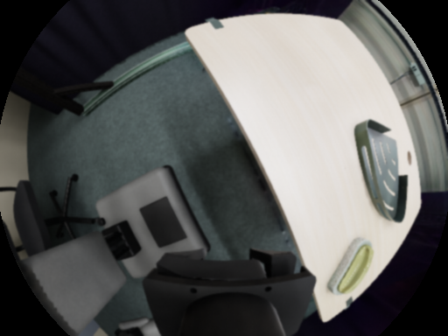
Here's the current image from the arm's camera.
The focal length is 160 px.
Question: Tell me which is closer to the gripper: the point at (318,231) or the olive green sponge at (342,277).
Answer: The point at (318,231)

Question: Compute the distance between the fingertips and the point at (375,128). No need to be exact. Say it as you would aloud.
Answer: Forty centimetres

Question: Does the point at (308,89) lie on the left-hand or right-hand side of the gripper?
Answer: Right

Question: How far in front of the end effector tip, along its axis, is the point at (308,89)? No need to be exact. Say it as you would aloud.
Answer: Six centimetres

